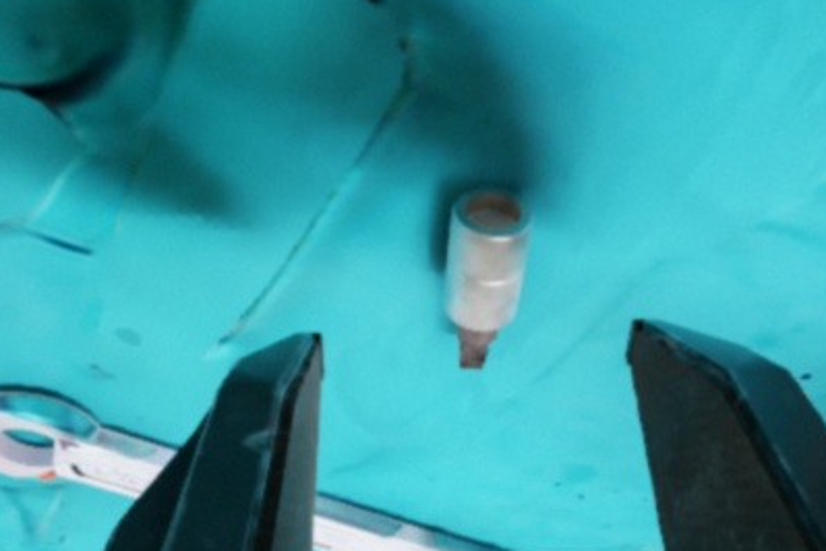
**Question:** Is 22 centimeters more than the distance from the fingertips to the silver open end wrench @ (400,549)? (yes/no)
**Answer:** yes

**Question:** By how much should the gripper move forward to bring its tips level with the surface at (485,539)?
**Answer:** Approx. 4.9 centimeters.

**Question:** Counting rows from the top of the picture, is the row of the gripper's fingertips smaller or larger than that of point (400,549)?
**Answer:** Smaller.

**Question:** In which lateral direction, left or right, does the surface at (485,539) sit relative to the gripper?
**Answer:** right

